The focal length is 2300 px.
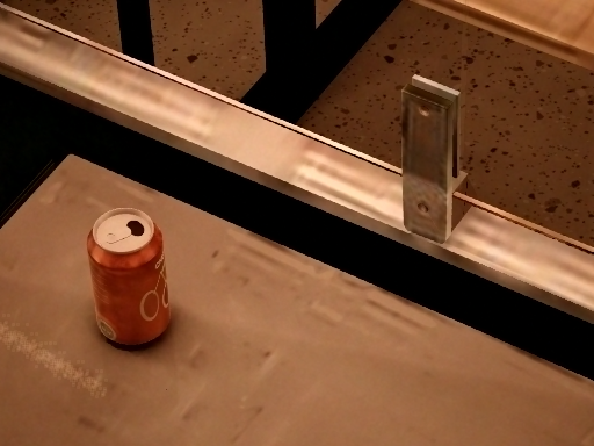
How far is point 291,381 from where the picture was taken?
6.669ft

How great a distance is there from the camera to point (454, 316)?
2345mm

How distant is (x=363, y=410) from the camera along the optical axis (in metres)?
2.008

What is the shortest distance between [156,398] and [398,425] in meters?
0.215

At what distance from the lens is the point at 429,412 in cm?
200.4

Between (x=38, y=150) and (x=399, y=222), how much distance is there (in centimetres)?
51.1

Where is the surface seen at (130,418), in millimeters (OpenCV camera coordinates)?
(-146, 171, 2009)

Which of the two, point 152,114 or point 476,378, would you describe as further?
point 152,114

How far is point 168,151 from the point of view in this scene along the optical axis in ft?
7.964

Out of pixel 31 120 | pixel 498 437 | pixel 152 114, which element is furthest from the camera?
pixel 31 120

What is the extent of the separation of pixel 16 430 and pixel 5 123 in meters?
0.635

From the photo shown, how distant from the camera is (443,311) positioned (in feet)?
7.708

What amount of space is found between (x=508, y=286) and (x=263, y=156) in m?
0.288

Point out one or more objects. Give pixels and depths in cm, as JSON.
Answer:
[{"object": "red soda can", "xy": [133, 271], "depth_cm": 198.8}]

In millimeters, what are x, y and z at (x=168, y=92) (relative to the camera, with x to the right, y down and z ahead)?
(-132, -135, 2373)

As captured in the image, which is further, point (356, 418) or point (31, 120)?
point (31, 120)

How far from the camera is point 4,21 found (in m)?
2.456

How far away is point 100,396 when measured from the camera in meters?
2.027
